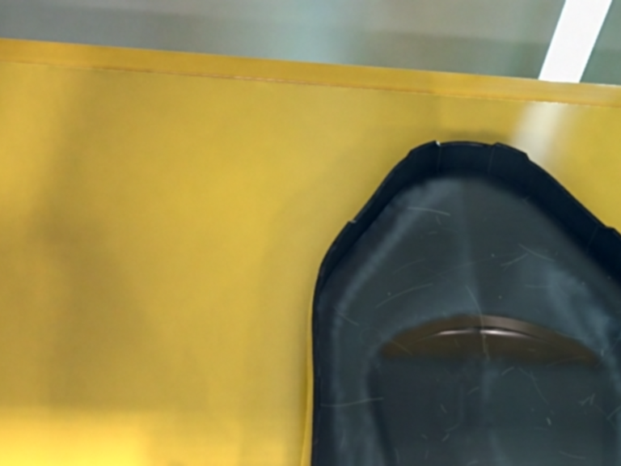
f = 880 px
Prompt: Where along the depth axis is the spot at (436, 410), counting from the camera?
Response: 29.8cm.

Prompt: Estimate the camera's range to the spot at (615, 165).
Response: 38.5cm.

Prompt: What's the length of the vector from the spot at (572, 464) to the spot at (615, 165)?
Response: 15.4cm.

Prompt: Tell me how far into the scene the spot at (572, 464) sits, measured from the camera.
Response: 28.5cm.

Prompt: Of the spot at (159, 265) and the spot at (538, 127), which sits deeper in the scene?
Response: The spot at (538, 127).

